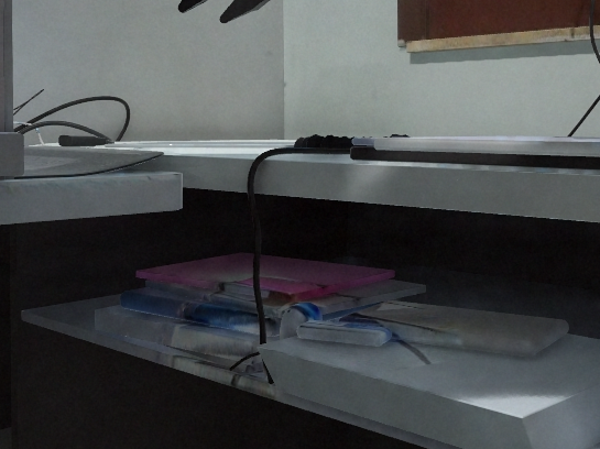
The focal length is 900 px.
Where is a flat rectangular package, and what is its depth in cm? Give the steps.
Position in the image: (501, 326)
Endpoints: (346, 315), (558, 339)
Apparent size = √((558 - 346)² + (339 - 315)²) = 213 px
Actual size ≈ 18.8 cm
Distance = focal length × actual size / apparent size = 900 × 18.8 / 213 = 79.4 cm
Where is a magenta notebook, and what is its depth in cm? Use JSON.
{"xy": [313, 283], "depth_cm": 92.7}
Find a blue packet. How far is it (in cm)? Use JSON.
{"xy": [205, 314], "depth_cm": 89.2}
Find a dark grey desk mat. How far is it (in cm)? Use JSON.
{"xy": [44, 160], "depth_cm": 91.8}
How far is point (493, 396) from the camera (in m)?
0.618
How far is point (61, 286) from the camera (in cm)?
116.0
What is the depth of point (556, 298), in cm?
117.3
